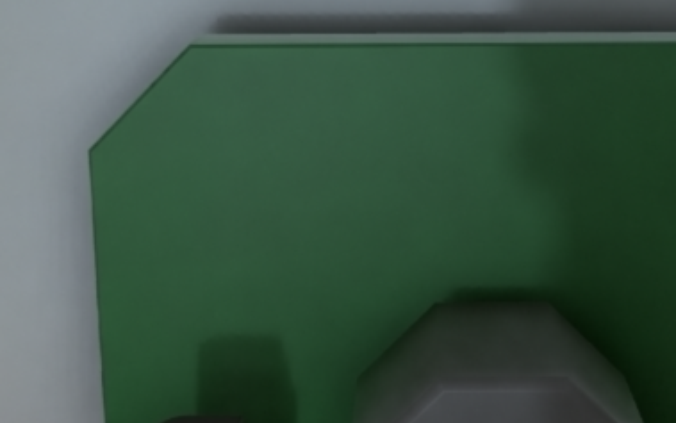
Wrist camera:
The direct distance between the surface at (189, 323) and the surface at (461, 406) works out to 3.1 centimeters.
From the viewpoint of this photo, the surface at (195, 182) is 13.1 centimeters away.
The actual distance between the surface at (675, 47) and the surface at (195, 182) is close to 4.3 centimeters.
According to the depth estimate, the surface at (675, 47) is 12.6 centimeters from the camera.
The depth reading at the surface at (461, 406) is 11.3 centimeters.
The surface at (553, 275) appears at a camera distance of 13.1 centimeters.
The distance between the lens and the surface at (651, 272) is 13.1 centimeters.
